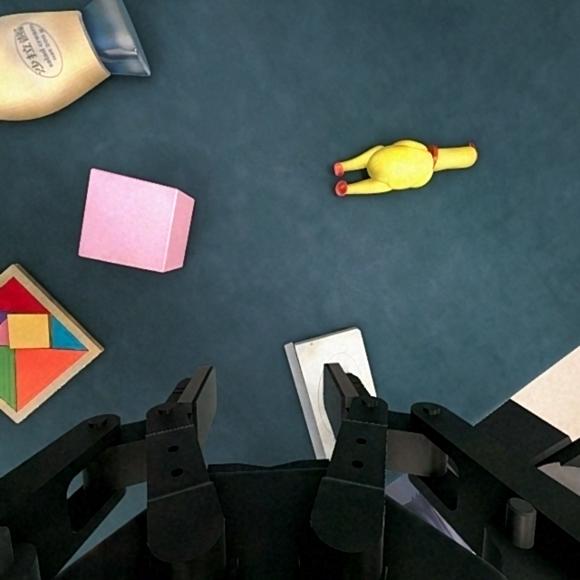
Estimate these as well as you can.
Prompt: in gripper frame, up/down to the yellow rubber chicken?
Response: up 13.7 cm

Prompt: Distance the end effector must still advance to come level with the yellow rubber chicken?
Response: 17.8 cm

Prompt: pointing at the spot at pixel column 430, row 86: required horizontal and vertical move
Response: right 16.7 cm, up 22.4 cm

